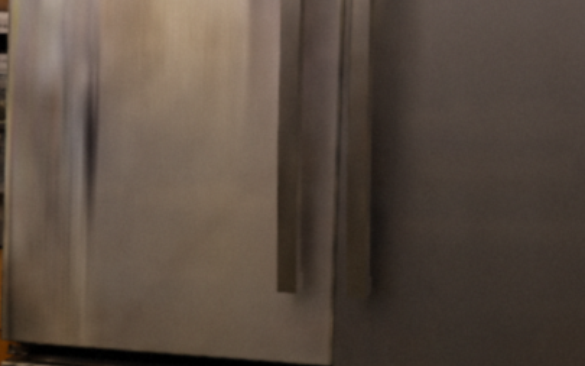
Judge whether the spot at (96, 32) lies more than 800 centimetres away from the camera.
no
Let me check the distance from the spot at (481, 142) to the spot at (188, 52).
40 centimetres
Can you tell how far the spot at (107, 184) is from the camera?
403 centimetres
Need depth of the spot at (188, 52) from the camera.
398 centimetres
